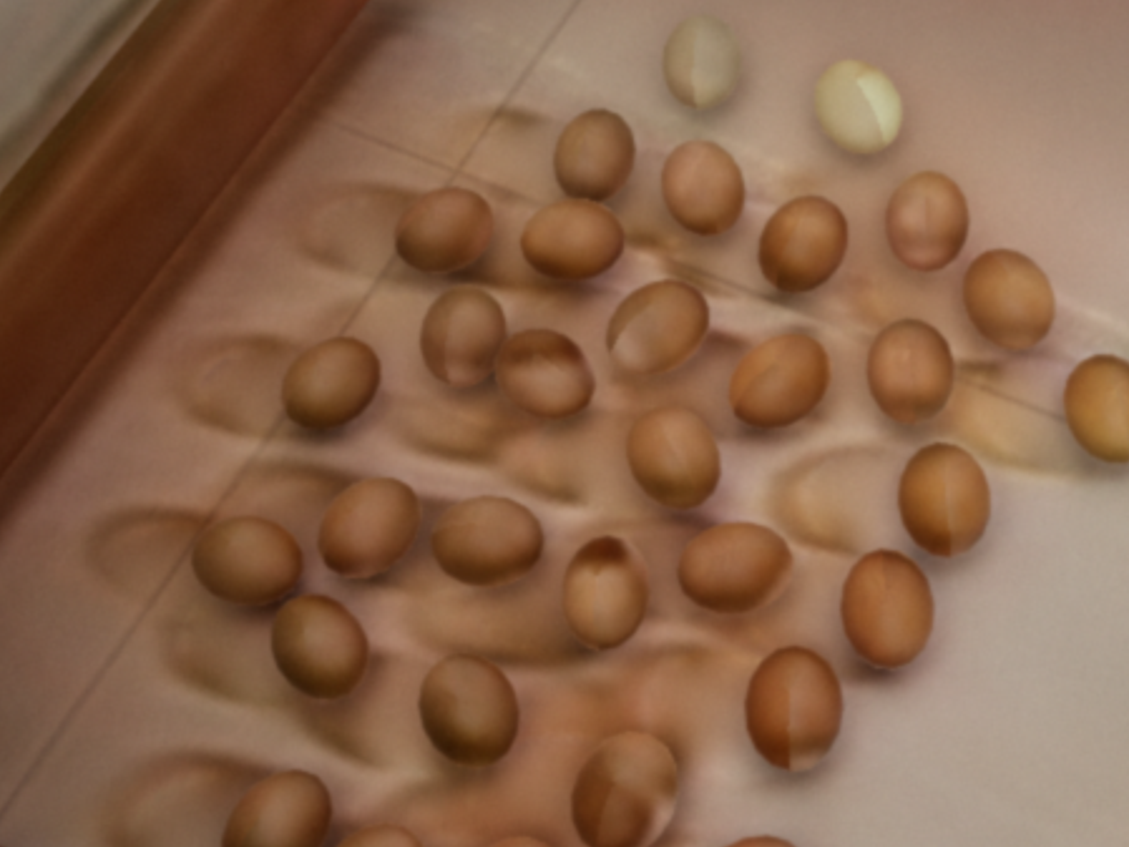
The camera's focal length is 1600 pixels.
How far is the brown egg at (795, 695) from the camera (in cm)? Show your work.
True size ≈ 5.3 cm
Edge pixels: (781, 768), (806, 646)
Size in the image = √((806 − 781)² + (768 − 646)²) = 125 px
Depth = focal length × true size ÷ size in the image = 1600 × 5.3 ÷ 125 = 67.8 cm
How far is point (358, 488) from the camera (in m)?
0.75
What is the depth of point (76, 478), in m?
0.81
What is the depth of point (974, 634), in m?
0.72
